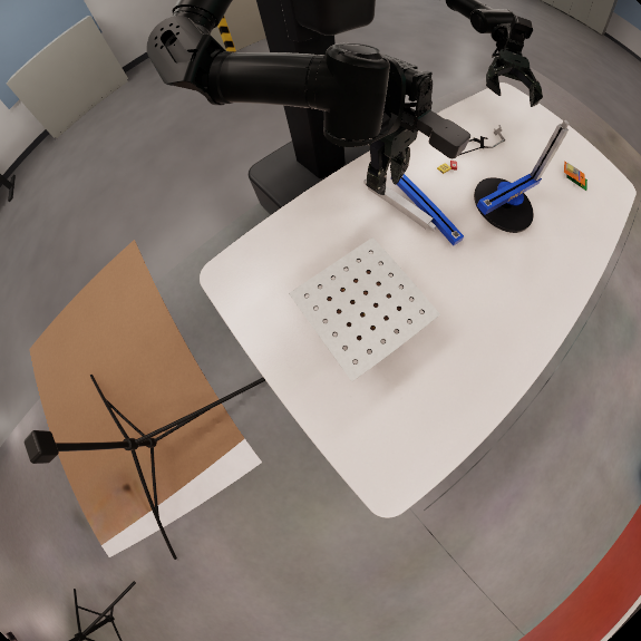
<question>Does the post located at <407, 205> or the panel located at <395, 320> sit farther from the camera?</question>
<answer>the post</answer>
<question>the depth at the rail located at <450, 231>? Report lengths in centimeters. Roughly is fine.</question>
<answer>55 cm</answer>
<question>Report the depth value at point <405, 196>. Report lengths in centimeters. Roughly is fine.</question>
<answer>60 cm</answer>
<question>Who is nearer to the camera, point <128, 531> or point <468, 411>?</question>
<answer>point <468, 411></answer>
<question>In three-dimensional space, how far apart are the rail located at <450, 231> and the panel located at <395, 320>? Report lengths in centimeters. Roughly is fine.</question>
<answer>25 cm</answer>
<question>Less than 68 cm between the lens and point <254, 492>? (yes/no)</question>
<answer>no</answer>
<question>Let me check the distance from the post located at <407, 205> to point <128, 531>. Report lengths in centimeters. Roughly is fine.</question>
<answer>187 cm</answer>
